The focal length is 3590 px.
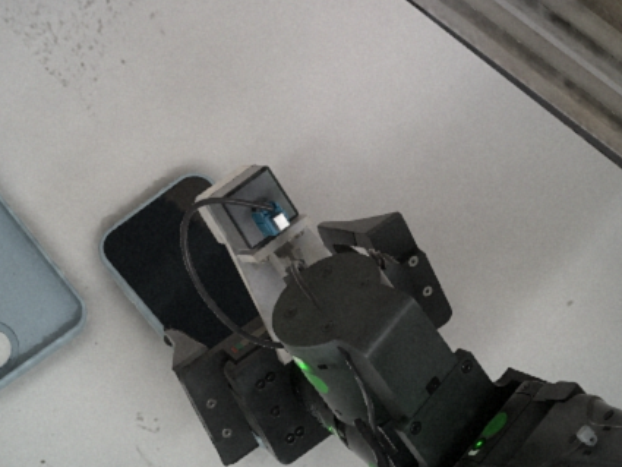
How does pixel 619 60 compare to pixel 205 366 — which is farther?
pixel 619 60

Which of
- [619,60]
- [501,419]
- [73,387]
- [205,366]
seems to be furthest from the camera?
[619,60]

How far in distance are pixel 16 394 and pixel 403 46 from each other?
0.29m

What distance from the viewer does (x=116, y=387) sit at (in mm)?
1873

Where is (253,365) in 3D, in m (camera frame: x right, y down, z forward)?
(-0.028, 0.064, 1.739)

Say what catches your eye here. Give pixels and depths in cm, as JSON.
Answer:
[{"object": "rounded rectangular slab", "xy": [126, 290], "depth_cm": 188.2}]

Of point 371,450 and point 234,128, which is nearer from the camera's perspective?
point 371,450

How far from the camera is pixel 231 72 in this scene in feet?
6.36

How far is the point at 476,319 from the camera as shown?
189.1 centimetres

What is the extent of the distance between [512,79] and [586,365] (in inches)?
6.93

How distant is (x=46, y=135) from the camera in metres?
1.92

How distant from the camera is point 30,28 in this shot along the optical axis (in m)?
1.95

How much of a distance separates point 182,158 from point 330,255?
0.20 meters

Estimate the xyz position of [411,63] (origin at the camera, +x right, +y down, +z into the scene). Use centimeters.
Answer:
(5.5, -9.2, 194.4)

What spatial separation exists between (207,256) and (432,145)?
0.455ft

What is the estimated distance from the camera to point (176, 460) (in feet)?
6.10

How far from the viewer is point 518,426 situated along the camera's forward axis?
5.333 feet

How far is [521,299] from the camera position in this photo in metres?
1.90
